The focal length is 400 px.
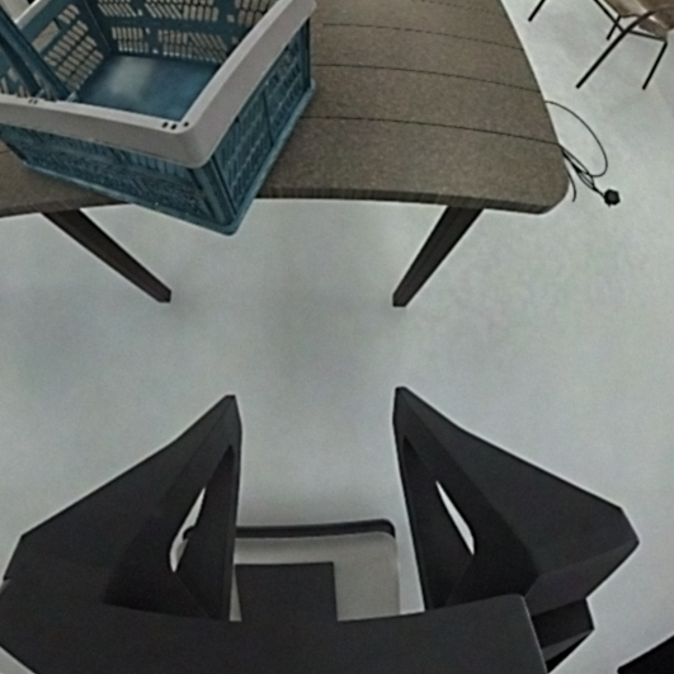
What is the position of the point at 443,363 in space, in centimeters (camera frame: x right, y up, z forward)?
(27.3, -6.9, 100.8)

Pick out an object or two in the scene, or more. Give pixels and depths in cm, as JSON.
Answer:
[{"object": "blue crate", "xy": [164, 144], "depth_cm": 21.0}]

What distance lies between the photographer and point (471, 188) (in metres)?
0.361

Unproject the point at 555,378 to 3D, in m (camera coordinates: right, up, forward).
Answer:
(0.611, -0.123, 1.014)

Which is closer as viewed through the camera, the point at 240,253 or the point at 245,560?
the point at 245,560

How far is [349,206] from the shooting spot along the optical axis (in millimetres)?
1074

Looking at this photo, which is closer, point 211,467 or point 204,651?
point 204,651

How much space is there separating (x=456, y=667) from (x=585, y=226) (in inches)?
54.93

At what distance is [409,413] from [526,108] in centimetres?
45.7

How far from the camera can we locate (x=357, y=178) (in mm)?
356

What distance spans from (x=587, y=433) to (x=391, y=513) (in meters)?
0.606

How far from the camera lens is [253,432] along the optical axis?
0.957 m

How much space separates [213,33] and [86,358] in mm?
938

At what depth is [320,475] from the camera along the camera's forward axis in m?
0.946

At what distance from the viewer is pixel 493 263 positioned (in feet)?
3.492

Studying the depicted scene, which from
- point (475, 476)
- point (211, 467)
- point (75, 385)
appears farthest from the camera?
point (75, 385)

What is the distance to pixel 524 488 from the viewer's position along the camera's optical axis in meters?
0.057

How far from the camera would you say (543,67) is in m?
1.242
